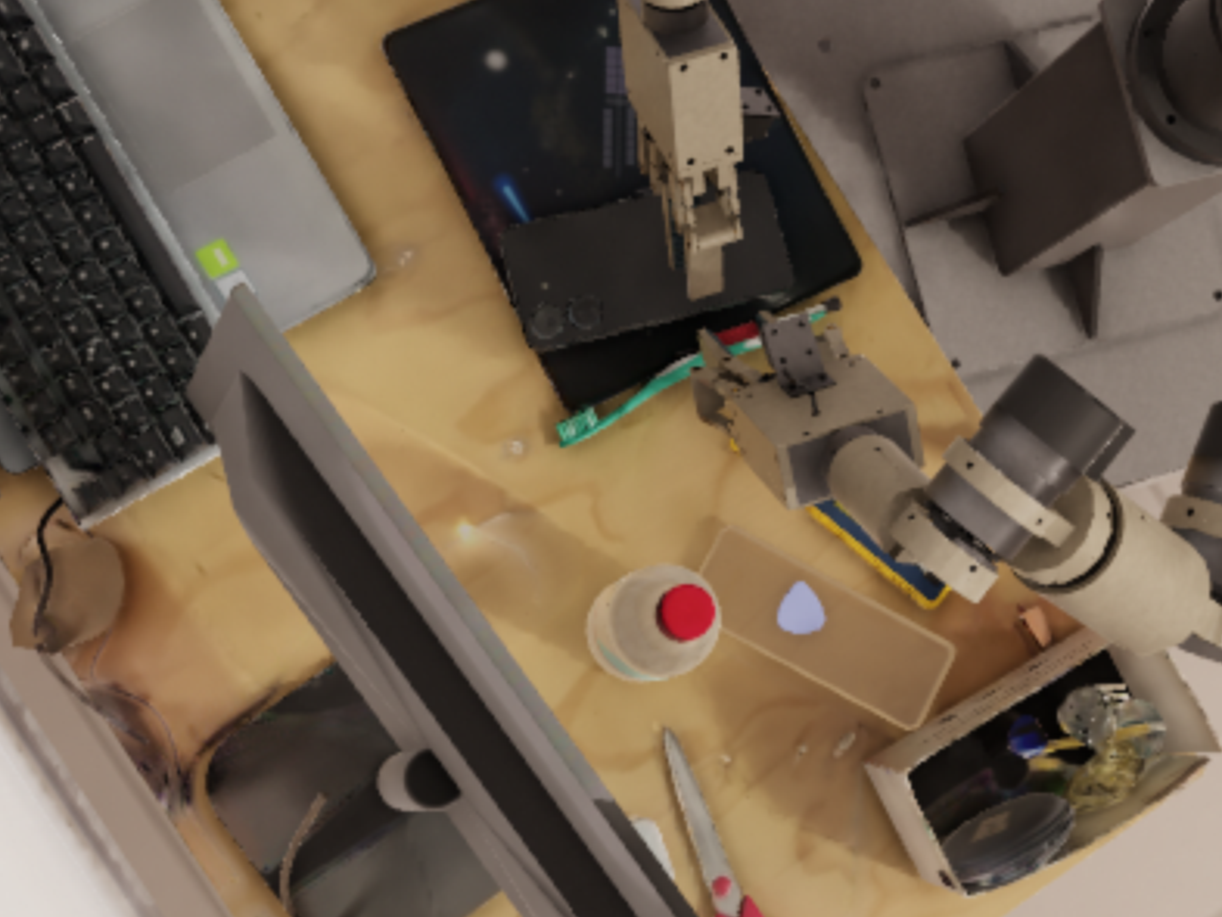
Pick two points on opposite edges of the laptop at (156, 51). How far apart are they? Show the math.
True size ≈ 9.2 cm
Edge pixels: (90, 91), (223, 12)
Size in pixels = √((223 − 90)² + (91 − 12)²) = 155 px
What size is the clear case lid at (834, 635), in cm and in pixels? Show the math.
True size ≈ 17.0 cm
Edge pixels: (703, 563), (938, 692)
Size in pixels = √((938 − 703)² + (692 − 563)²) = 268 px
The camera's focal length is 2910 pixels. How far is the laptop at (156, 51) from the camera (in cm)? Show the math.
Depth = focal length × true size ÷ size in pixels = 2910 × 9.2 ÷ 155 = 172.7 cm
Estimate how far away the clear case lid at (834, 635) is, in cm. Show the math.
Depth = focal length × true size ÷ size in pixels = 2910 × 17.0 ÷ 268 = 184.6 cm
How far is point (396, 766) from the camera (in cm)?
160.4
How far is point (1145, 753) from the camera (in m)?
1.841
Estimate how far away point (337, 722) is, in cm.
173.2
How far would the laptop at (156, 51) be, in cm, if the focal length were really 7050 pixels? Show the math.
Depth = focal length × true size ÷ size in pixels = 7050 × 9.2 ÷ 155 = 418.5 cm
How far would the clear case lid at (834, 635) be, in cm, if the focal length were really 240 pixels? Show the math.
Depth = focal length × true size ÷ size in pixels = 240 × 17.0 ÷ 268 = 15.2 cm
